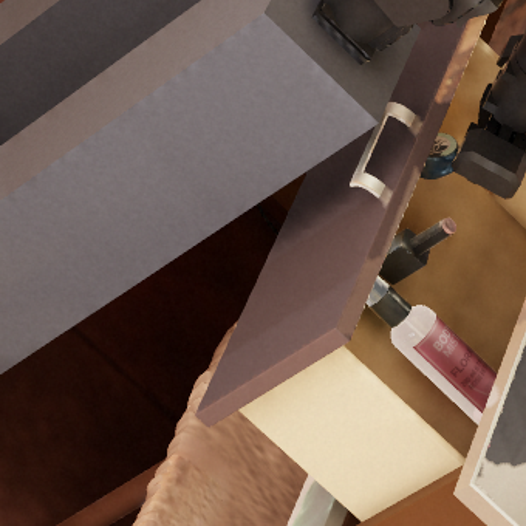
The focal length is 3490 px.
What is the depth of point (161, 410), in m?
3.879
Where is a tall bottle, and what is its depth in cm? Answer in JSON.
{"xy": [444, 345], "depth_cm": 315.4}
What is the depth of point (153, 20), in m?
3.558
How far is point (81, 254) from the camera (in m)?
3.172
